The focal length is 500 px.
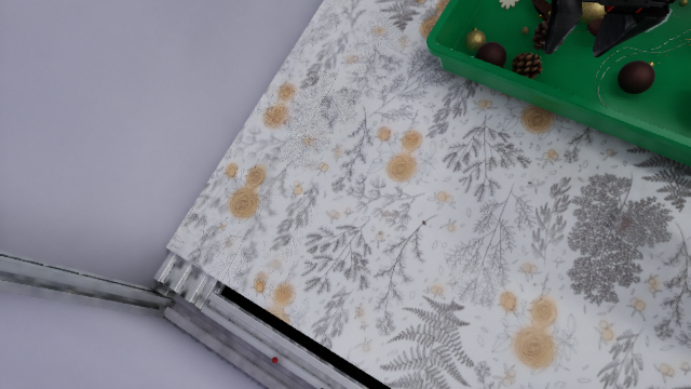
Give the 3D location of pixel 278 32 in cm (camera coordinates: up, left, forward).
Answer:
(23.2, 9.7, 71.7)

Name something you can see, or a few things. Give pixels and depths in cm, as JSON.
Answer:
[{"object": "brown ball ornament", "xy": [637, 80], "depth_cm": 58.6}]

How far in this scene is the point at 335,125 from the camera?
0.70 meters

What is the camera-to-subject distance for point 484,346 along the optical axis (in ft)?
1.85

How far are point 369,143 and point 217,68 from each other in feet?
0.72

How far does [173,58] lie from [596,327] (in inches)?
22.03

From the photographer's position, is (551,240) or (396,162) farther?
(396,162)

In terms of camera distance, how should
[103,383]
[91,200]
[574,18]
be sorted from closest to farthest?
[103,383], [574,18], [91,200]

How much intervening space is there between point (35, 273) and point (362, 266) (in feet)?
1.15

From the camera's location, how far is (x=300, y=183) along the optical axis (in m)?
0.68

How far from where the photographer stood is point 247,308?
2.268 feet

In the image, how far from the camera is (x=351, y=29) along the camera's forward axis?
2.435 ft

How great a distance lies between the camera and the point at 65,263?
55.9 cm

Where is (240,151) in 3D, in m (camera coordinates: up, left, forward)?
(0.061, 0.151, 0.716)

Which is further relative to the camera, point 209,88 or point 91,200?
point 209,88

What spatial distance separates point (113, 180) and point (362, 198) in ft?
0.98

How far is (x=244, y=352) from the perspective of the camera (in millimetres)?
675

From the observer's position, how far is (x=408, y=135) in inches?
26.28
